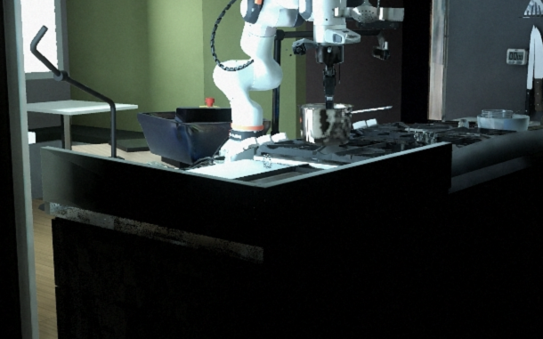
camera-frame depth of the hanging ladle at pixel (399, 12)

About 1.9 meters

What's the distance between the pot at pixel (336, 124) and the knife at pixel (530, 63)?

About 1.3 meters

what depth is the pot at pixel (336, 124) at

About 2.2 meters

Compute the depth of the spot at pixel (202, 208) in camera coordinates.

About 1.5 meters

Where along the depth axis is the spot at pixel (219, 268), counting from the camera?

About 1.5 meters

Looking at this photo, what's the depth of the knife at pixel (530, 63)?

About 3.2 meters

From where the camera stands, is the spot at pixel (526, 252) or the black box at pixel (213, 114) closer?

The spot at pixel (526, 252)

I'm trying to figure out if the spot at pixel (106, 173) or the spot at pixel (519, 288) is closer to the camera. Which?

The spot at pixel (106, 173)

